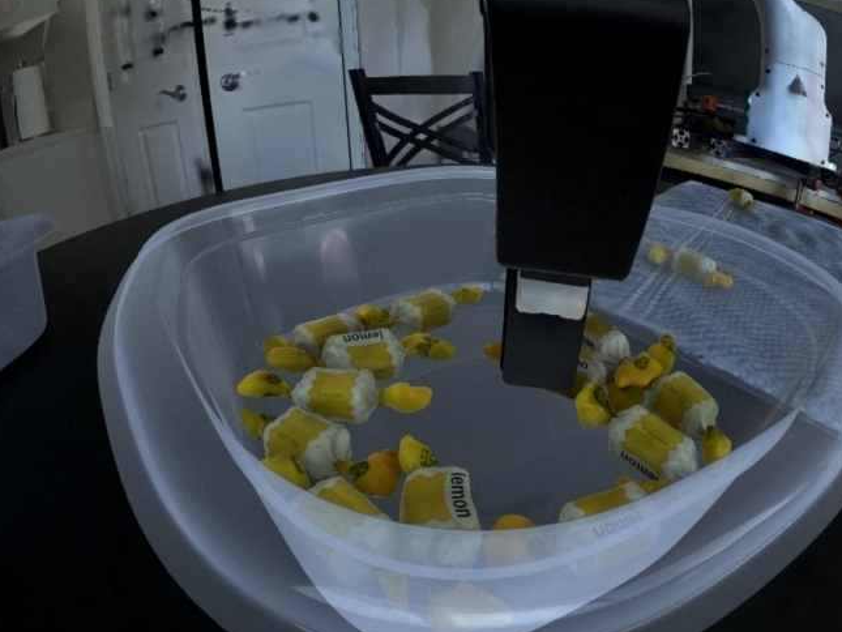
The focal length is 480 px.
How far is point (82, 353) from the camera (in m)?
0.190
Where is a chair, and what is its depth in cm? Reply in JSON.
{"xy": [430, 82], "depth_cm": 109.0}
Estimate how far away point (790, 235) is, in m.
0.267
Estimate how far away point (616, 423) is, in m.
0.110
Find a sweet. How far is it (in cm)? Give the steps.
Location: (375, 345)
Edges: (279, 369), (451, 344)
Apparent size = √((451 − 279)² + (369 − 344)²) = 174 px
Real size ≈ 5.8 cm
Distance = focal length × real size / apparent size = 480 × 5.8 / 174 = 16.0 cm
